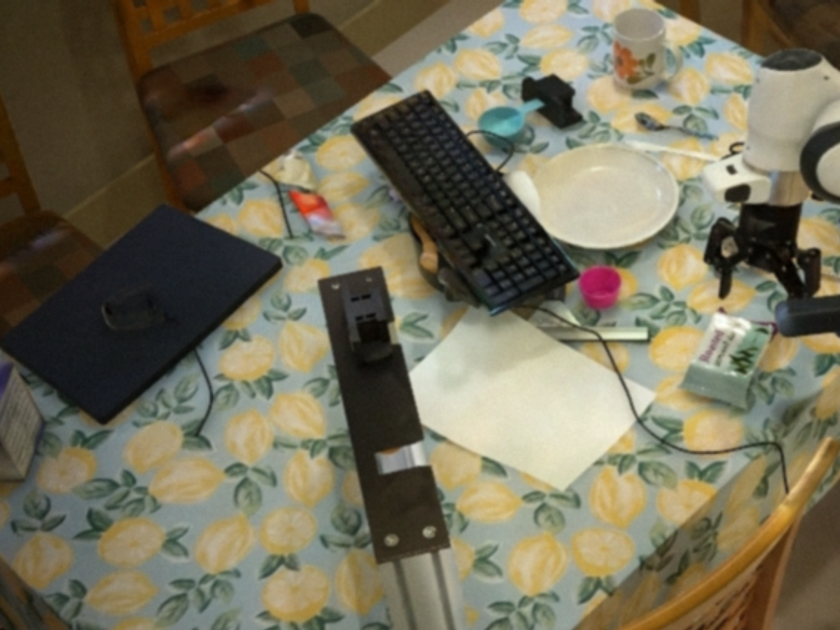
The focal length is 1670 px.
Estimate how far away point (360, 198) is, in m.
2.463
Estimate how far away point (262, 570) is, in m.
2.022
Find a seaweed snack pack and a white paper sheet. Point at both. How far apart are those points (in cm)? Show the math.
Seaweed snack pack: pixel (735, 361), depth ≈ 215.1 cm
White paper sheet: pixel (462, 383), depth ≈ 218.8 cm
Difference across the image ≈ 35.6 cm
Depth difference = 218.8 - 215.1 = 3.7 cm
Distance = √(difference across the image² + depth difference²) = √(35.6² + 3.7²) = 35.8 cm
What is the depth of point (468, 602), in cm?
197.3
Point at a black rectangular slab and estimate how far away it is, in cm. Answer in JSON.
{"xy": [197, 278], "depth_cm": 234.4}
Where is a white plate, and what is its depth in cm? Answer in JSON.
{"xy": [573, 191], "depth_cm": 243.5}
